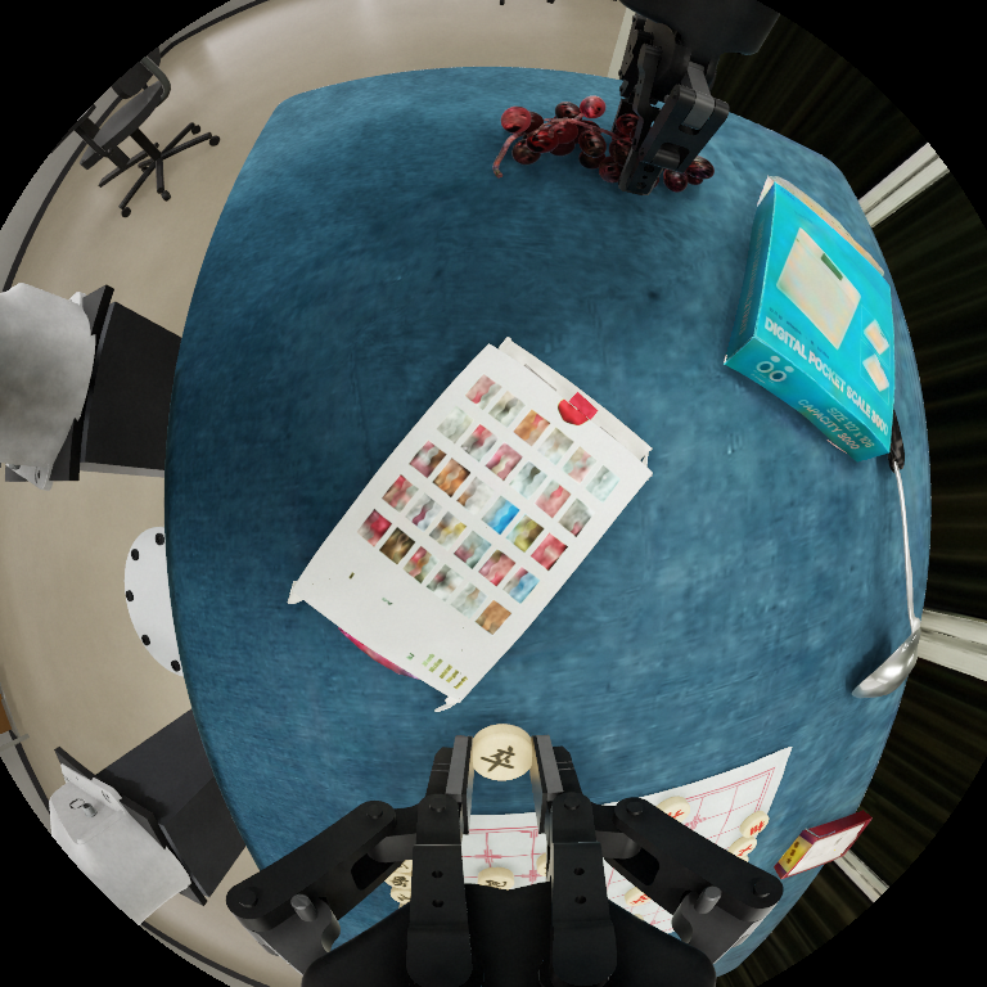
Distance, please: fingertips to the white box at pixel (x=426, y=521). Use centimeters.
10.6 centimeters away.
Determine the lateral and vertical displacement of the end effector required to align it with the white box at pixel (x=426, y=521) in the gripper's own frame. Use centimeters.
Shift 3.2 centimeters to the left and 9.3 centimeters up.
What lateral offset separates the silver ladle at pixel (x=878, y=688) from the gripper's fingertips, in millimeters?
Should be 277 millimeters to the right.
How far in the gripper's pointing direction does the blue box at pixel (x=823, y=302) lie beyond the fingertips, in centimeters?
That'd be 3.0 centimeters.
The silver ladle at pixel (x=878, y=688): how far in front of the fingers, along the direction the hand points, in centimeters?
About 2.9 centimeters.
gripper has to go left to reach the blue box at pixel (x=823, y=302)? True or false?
False
